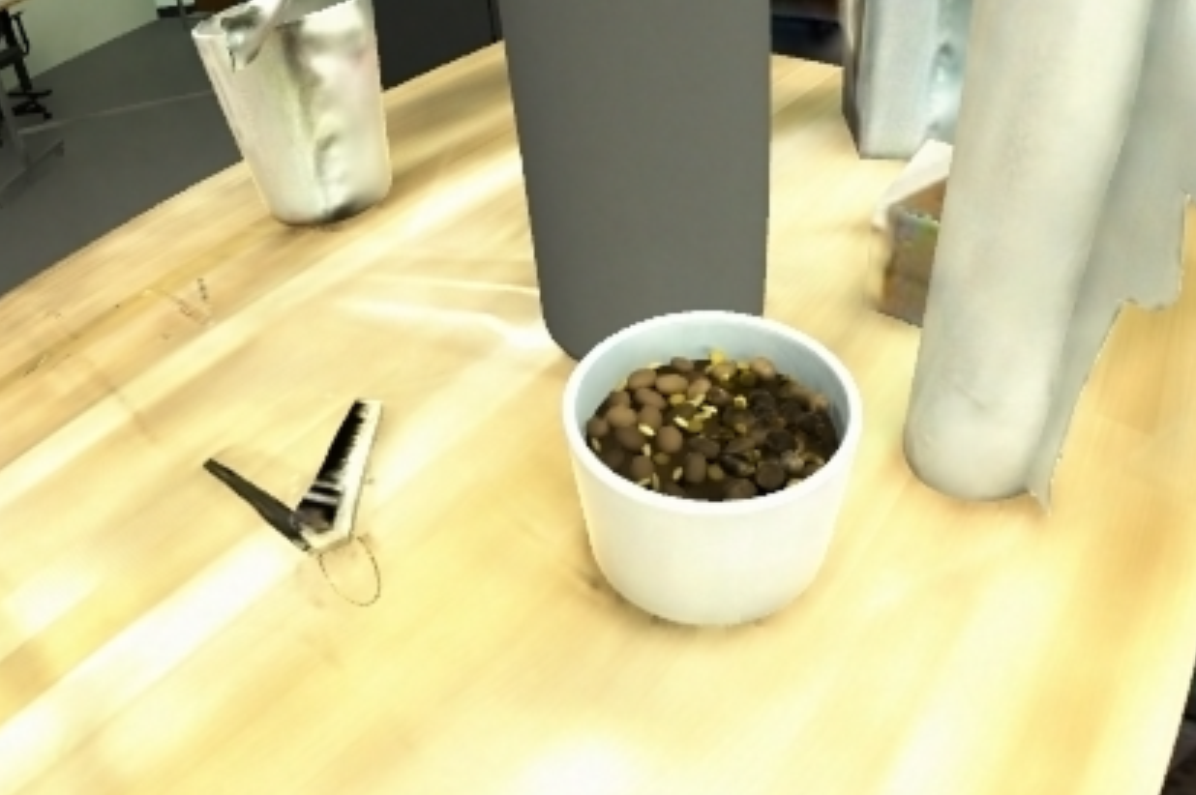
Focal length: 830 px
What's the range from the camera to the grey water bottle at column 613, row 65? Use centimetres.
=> 23.2 cm
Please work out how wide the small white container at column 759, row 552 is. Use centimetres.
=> 7.0 cm
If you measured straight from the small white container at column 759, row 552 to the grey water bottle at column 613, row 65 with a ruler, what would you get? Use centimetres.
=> 14.3 cm
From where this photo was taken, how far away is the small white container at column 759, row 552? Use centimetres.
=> 19.8 cm
